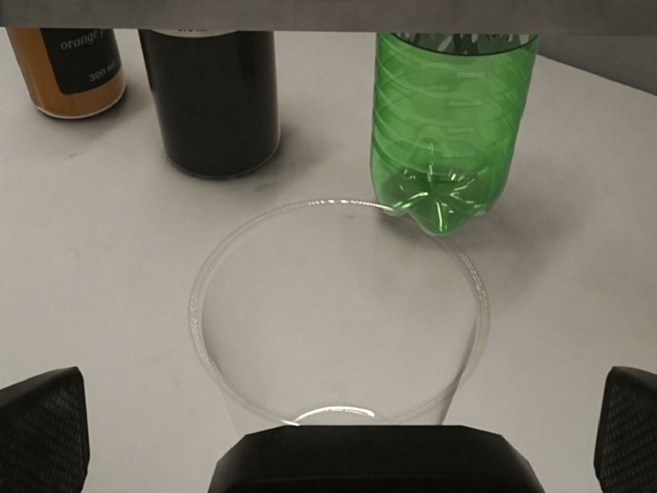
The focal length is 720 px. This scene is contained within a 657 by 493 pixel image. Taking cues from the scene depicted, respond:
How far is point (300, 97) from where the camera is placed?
0.395 m

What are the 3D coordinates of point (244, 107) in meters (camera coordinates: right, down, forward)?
(-0.038, -0.062, 0.323)

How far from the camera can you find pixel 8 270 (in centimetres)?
30.8

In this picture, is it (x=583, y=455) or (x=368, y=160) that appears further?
(x=368, y=160)

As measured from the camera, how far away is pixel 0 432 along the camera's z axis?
102 mm

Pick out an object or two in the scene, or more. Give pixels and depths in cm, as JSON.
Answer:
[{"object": "transparent cup", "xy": [323, 317], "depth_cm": 22.9}]

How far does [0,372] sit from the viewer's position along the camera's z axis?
0.894 feet

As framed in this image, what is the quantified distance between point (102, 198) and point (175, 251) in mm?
52

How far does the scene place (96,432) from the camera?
25.5cm

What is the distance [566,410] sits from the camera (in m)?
0.260

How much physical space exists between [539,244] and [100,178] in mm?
209

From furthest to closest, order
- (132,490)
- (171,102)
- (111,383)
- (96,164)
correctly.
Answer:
(96,164), (171,102), (111,383), (132,490)

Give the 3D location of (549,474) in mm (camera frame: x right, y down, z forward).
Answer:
(75, 77, 243)

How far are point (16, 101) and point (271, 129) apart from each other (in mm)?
152

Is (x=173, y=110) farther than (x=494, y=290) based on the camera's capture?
Yes

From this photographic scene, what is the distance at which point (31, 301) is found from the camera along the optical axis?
29.6 centimetres

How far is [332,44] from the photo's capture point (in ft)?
1.421

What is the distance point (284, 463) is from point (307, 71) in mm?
390
